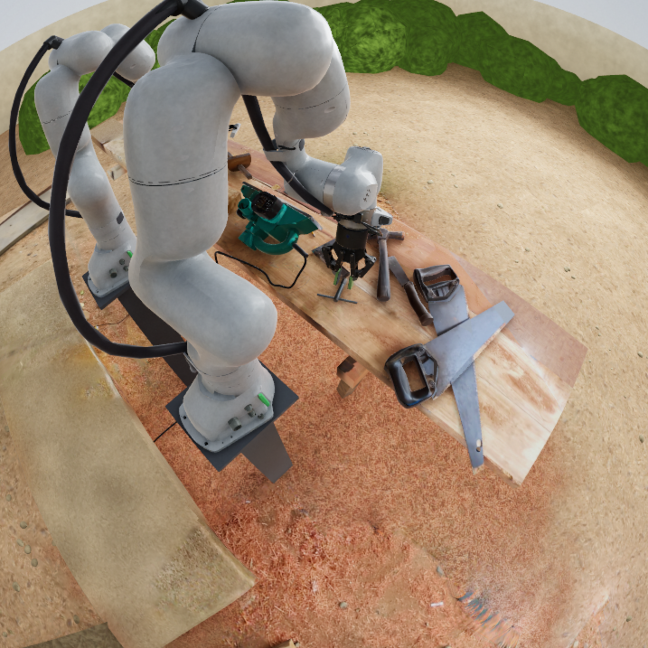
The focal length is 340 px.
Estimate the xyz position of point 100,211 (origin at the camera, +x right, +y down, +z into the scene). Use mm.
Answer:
(-569, -290, 721)

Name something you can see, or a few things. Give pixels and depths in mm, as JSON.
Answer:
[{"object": "teal electric hand planer", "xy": [270, 209], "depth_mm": 853}, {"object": "chisel", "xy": [393, 262], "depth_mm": 950}, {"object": "hand saw", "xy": [449, 364], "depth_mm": 760}]

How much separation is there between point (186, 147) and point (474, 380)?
2.408ft

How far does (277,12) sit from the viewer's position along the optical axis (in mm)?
208

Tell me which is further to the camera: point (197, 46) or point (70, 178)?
point (70, 178)

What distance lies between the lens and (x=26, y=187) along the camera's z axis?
594 mm

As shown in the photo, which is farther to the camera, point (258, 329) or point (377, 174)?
point (377, 174)

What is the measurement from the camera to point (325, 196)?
62.4 centimetres

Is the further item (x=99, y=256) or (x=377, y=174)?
(x=99, y=256)

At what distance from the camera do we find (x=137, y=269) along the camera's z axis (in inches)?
15.72

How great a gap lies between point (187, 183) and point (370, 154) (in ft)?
1.51

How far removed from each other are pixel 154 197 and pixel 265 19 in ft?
0.64

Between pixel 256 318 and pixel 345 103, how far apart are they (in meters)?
0.32

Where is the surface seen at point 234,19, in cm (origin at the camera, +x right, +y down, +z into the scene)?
(-8.0, -27.6, 21.8)

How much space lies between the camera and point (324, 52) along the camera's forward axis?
0.817 feet

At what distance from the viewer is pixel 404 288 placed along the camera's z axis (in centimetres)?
88.3

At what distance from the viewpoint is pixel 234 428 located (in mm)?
645

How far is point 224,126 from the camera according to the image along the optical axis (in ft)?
0.94
